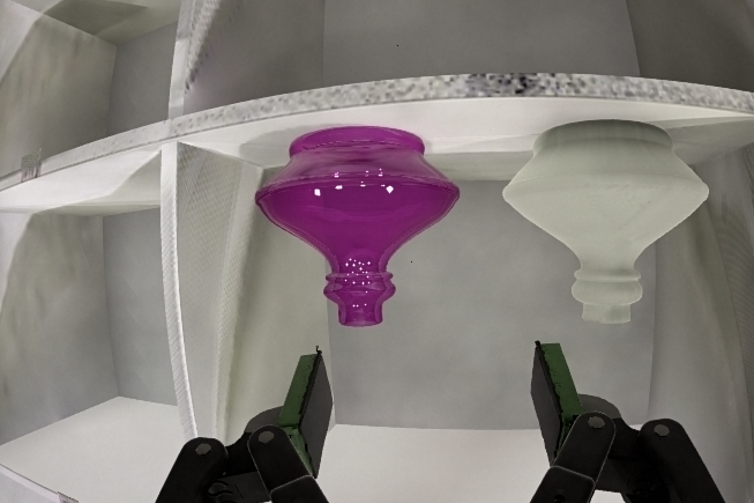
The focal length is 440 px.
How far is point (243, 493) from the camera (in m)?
0.110
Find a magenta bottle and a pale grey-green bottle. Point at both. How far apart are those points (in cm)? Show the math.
Magenta bottle: at (383, 207), depth ~ 25.1 cm
Pale grey-green bottle: at (597, 180), depth ~ 21.6 cm
Offset in the image plane ~ 11.6 cm
Depth offset = 25.1 - 21.6 = 3.5 cm
Total distance = sqrt(offset in the image plane**2 + depth offset**2) = sqrt(11.6**2 + 3.5**2) = 12.1 cm
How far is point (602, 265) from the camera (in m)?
0.269
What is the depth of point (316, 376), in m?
0.141
